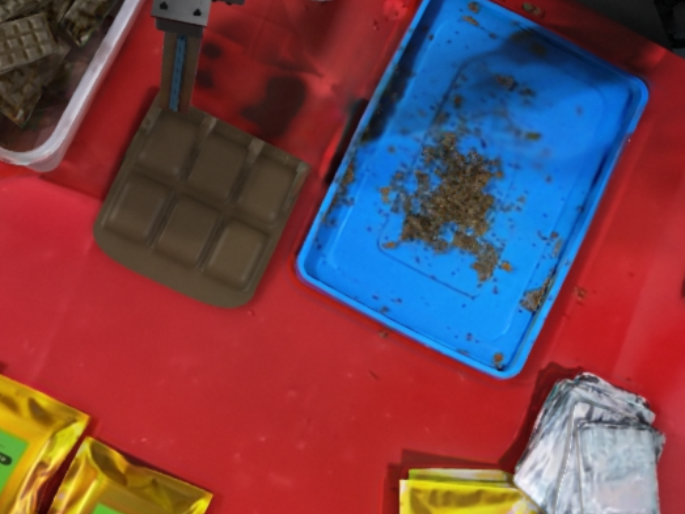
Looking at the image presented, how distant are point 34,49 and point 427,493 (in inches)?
13.96

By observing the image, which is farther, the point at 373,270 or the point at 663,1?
the point at 663,1

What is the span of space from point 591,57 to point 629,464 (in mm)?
271

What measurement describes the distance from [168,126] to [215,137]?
1.21 inches

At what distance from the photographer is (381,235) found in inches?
27.59

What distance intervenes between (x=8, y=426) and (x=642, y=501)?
38.8 centimetres

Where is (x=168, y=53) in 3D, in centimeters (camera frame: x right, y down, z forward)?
(-9.5, -11.1, 58.9)

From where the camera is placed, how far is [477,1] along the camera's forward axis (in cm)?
72.9

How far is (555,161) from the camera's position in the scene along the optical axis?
2.375 ft

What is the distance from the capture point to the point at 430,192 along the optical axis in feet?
2.32

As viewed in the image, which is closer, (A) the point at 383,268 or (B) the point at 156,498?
(B) the point at 156,498

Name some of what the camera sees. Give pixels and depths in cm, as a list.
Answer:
- foil wrapped bar (538,467): 67.3 cm
- blue tray (570,108): 73.2 cm
- brown chocolate mold (174,181): 68.4 cm

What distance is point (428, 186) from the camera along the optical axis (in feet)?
2.32

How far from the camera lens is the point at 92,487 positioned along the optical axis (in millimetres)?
638

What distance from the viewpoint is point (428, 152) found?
0.71 meters

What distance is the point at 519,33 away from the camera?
2.417ft

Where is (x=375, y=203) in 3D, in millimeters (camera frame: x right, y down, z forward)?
(21, -35, 704)

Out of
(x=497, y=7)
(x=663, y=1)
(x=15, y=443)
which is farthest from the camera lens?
(x=663, y=1)
